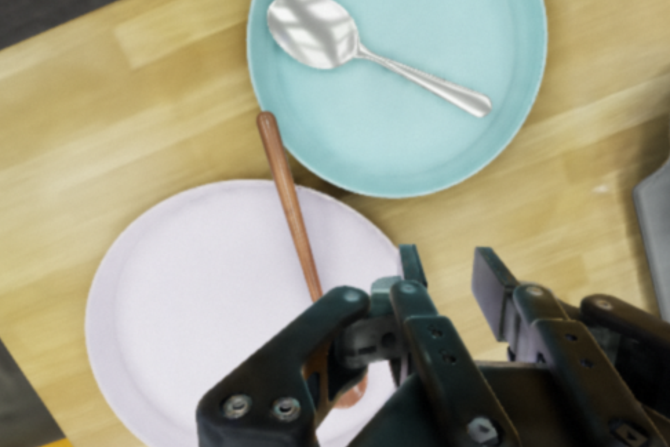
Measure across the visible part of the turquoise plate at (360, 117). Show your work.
Real size ≈ 18.8 cm
Edge pixels: (247, 39), (547, 39)
Apparent size = 547 - 247 = 300 px
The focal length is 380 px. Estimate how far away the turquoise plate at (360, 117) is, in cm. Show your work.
Distance = focal length · real size / apparent size = 380 · 18.8 / 300 = 23.8 cm
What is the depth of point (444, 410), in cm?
7.0
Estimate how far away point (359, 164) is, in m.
0.266
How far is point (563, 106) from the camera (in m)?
0.264
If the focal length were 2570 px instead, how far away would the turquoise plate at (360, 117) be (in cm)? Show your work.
Distance = focal length · real size / apparent size = 2570 · 18.8 / 300 = 161.1 cm
